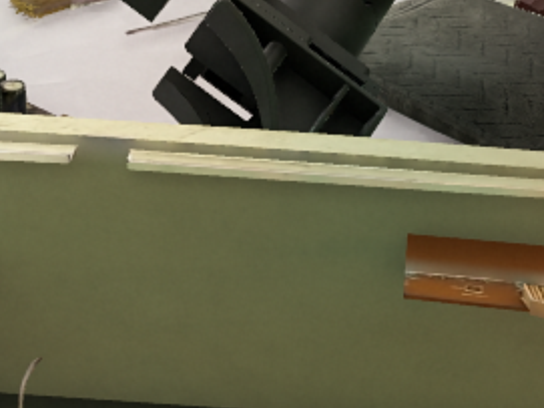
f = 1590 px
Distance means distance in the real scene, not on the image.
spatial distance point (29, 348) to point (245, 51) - 18.0 centimeters
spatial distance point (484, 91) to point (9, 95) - 29.3 centimeters
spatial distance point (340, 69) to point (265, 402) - 18.9 centimeters
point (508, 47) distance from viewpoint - 105.5 centimeters
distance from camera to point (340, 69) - 82.3 centimeters
